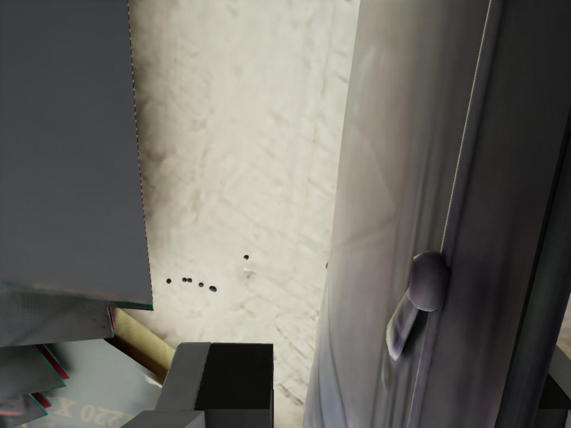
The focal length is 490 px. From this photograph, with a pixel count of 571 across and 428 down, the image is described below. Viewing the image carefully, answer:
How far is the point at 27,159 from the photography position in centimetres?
22.5

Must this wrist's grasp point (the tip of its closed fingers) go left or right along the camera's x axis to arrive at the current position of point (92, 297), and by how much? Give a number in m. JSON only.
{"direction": "left", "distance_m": 0.116}

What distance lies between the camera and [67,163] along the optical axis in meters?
0.230

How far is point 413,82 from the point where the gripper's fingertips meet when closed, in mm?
53

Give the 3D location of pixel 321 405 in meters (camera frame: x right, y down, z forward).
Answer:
(0.012, 0.065, 0.165)

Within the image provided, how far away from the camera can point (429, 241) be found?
7.6 cm

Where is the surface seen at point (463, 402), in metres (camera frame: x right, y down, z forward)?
(0.023, 0.024, 0.062)

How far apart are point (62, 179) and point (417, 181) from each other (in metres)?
0.197

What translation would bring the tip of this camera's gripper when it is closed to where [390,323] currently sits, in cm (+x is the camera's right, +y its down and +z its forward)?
(0.6, -0.7, 0.6)

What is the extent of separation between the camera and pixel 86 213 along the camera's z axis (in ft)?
0.792

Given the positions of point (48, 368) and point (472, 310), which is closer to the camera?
point (472, 310)

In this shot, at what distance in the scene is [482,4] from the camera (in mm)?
61

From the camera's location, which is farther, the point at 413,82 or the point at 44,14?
the point at 44,14

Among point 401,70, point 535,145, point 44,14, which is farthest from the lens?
point 44,14

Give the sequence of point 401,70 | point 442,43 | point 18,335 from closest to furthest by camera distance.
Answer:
point 442,43 → point 401,70 → point 18,335

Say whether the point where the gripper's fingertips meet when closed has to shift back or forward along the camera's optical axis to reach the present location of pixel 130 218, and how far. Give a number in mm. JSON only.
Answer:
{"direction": "forward", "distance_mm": 167}

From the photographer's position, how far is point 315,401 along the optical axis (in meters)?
0.174

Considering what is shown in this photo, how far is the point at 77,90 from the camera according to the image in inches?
8.62

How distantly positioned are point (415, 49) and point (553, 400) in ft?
0.205

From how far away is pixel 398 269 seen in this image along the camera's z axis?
92 mm

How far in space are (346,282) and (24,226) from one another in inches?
6.68

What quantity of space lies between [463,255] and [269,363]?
31mm

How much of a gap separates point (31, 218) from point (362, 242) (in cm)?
17.7

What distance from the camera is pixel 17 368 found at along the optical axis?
0.974ft

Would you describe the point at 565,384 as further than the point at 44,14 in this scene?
No

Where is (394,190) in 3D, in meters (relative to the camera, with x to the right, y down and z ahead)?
(0.022, -0.005, 0.099)

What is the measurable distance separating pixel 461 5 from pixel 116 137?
0.638 feet
